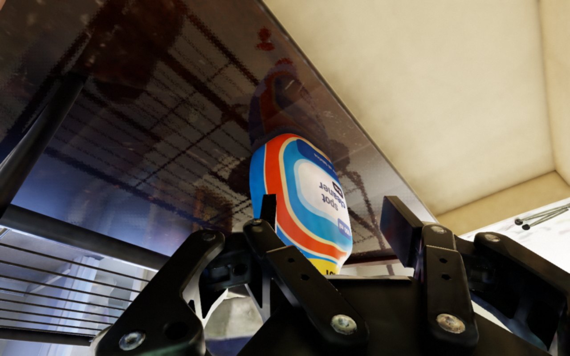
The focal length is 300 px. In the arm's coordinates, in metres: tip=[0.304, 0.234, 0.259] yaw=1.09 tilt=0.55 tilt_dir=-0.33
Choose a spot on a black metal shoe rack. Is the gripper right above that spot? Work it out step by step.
Black metal shoe rack: at (14, 176)
Going straight down, the gripper lands at: (294, 60)
Error right in the picture: about -0.194 m
Error up in the picture: about -0.010 m
Picture right, in the arm's axes = (cos(yaw), sin(yaw)) = (cos(1.09), sin(1.09)) = (0.462, 0.887)
Picture up, in the arm's axes = (-sin(yaw), cos(yaw)) = (-0.887, 0.462)
Move = error right * picture right + error up * picture up = -0.194 * (0.462, 0.887) + (-0.010) * (-0.887, 0.462) = (-0.081, -0.177) m
Target = tip + move = (0.304, 0.234) + (-0.081, -0.177) = (0.223, 0.057) m
Length of the move = sqrt((-0.081)^2 + (-0.177)^2) = 0.195 m
Lined up (within 0.02 m)? 0.195 >= 0.02, so no
